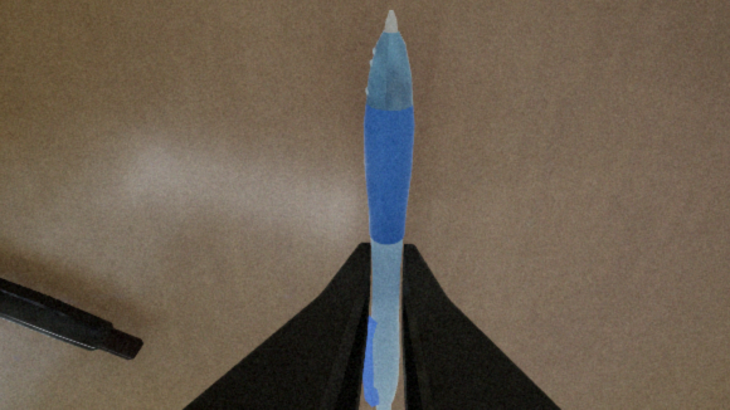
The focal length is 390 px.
Tool tip moves 2 cm along its heading. Still short of the black mechanical pencil at (29, 313) afterwards?
1: No
2: Yes
1
how far left or right do the fingers have to go to be in line with the black mechanical pencil at (29, 313)
1: left 13 cm
2: right 13 cm
1
